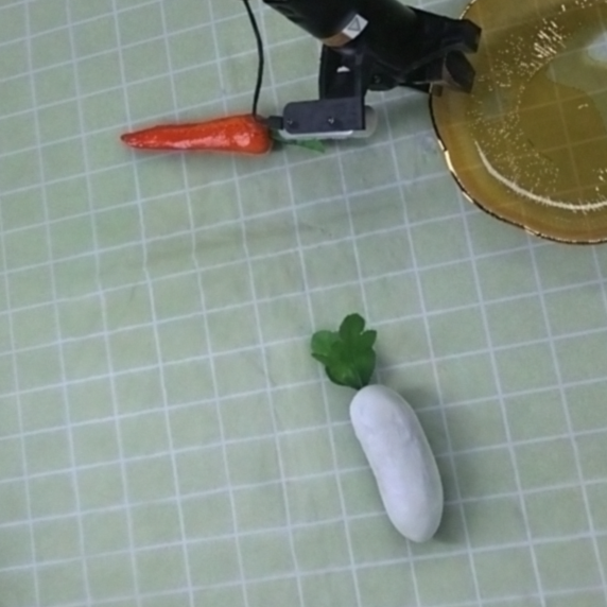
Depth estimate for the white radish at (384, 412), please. Approximately 85.7 centimeters.
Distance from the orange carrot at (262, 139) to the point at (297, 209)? Approximately 6.9 centimeters.
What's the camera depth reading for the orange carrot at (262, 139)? Approximately 94.4 centimeters.
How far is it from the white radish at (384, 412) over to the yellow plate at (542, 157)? Approximately 25.5 centimeters.
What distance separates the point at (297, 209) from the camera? Approximately 95.7 centimeters.
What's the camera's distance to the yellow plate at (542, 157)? Approximately 91.8 centimeters.
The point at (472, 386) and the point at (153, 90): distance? Approximately 40.4 centimeters.
